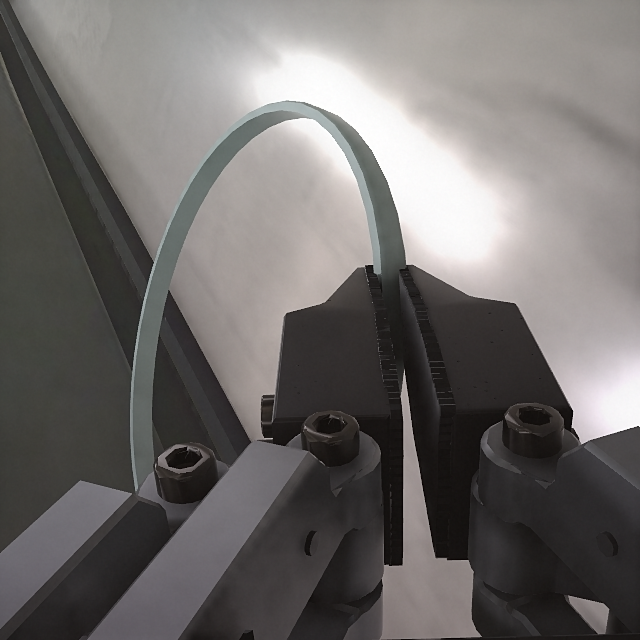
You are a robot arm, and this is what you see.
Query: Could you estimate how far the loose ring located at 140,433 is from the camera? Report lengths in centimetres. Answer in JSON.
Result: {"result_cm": 20.4}
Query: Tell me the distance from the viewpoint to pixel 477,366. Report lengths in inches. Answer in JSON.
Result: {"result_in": 3.3}
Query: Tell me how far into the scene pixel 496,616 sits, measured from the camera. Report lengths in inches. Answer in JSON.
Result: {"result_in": 2.9}
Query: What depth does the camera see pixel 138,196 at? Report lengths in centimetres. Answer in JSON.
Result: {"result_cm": 39.3}
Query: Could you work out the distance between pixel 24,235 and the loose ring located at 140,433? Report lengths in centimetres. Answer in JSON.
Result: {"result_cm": 24.7}
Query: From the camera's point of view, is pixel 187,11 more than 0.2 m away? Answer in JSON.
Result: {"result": true}
